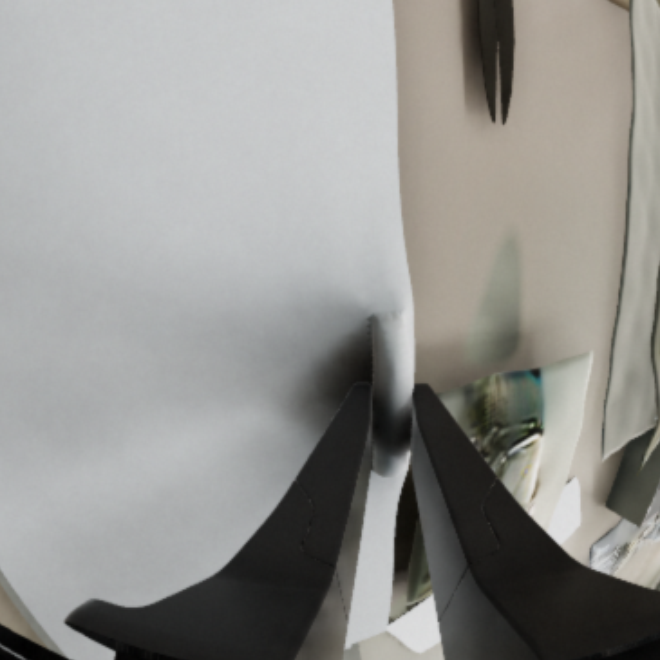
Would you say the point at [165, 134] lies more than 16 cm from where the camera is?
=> no
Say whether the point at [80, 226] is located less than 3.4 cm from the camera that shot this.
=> no
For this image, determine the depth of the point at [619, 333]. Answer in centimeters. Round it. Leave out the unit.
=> 18
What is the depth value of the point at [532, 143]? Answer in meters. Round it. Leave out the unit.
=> 0.14
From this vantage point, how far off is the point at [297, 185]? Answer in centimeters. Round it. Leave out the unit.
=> 9
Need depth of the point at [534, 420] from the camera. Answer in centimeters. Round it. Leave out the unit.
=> 14
